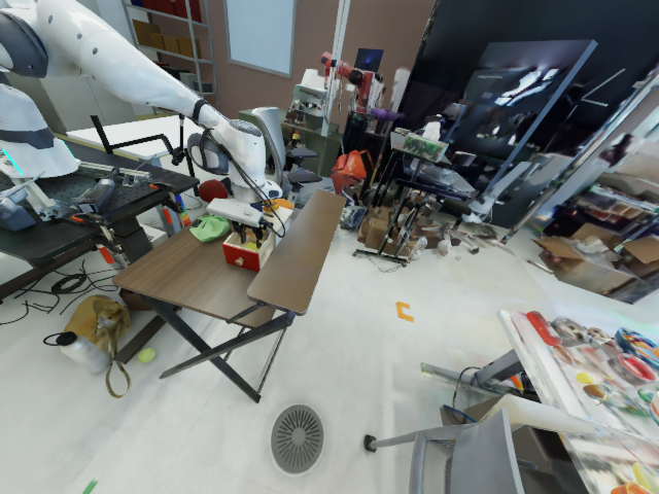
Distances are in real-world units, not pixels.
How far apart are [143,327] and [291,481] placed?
1.034 metres

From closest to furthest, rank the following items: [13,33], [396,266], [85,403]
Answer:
[13,33], [85,403], [396,266]

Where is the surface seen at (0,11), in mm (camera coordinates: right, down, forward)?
(-604, -432, 390)

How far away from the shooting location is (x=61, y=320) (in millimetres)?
1098

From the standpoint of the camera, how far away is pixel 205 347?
76.3 centimetres

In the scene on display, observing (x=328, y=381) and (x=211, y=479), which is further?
(x=328, y=381)

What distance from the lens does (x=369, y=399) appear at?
43.23 inches

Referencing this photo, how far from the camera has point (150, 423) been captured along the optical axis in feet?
2.887

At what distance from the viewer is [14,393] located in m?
0.869

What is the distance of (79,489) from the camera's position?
0.728 meters

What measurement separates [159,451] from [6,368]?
2.585ft

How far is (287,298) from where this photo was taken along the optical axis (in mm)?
490

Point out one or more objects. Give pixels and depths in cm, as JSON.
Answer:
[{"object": "flask", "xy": [93, 358], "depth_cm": 91.1}]

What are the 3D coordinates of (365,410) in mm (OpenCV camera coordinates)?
(178, 816, 1061)

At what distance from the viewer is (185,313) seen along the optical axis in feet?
4.102

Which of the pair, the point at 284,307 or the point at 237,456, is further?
the point at 237,456

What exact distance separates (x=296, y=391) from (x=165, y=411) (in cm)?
56.2

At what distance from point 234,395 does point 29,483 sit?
640 mm
